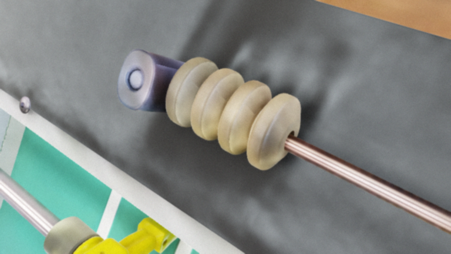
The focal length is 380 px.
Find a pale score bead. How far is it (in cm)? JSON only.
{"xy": [269, 129], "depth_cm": 12.9}
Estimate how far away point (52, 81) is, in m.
0.235
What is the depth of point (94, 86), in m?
0.218
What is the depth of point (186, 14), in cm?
18.8
